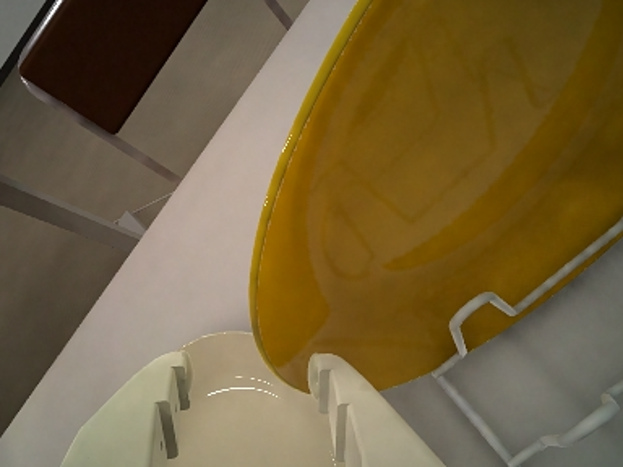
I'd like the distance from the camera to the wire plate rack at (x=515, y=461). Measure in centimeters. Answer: It's about 16.1 centimeters away.
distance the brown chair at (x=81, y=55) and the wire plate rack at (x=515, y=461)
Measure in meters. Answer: Straight line: 0.721 meters.
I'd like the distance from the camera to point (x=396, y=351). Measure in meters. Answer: It's about 0.176 meters away.
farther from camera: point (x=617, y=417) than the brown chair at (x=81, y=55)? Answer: no
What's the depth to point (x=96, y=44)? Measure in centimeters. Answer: Roughly 59.8 centimeters from the viewpoint.
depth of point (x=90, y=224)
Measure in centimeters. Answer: The camera is 117.3 centimeters from point (x=90, y=224).
